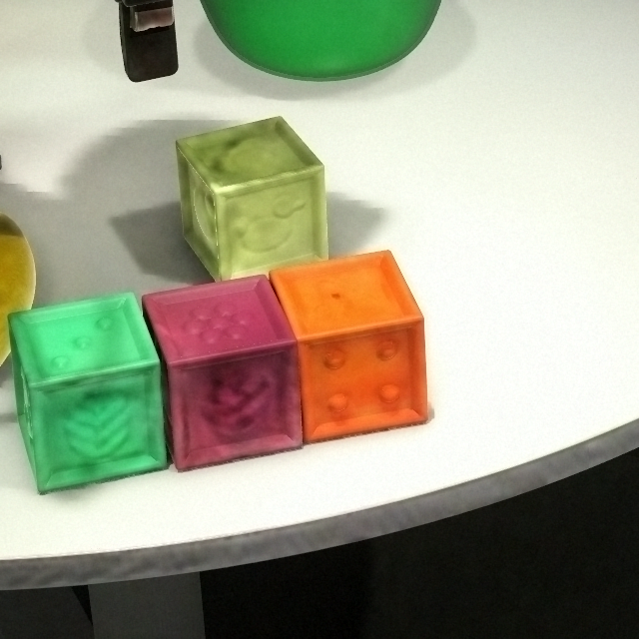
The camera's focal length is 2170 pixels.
If I'm looking through this camera, how far away is the green block near column 107, row 432? Give it in cm. Answer: ~87.4 centimetres
How far from the camera would you say the orange block near column 376, row 336 is? Give it in cm. Answer: ~88.2 centimetres
What depth would a depth sensor at the camera report for the dark pink block near column 235, row 344? Give it in cm. Answer: ~87.2 centimetres
Can you tell if the spot at pixel column 611, row 196 is more than 200 centimetres away from the camera? Answer: Nope
Tell me how far into the scene the spot at pixel column 393, row 136 sits, measured from the camera. Give it in cm. Answer: ~111.7 centimetres
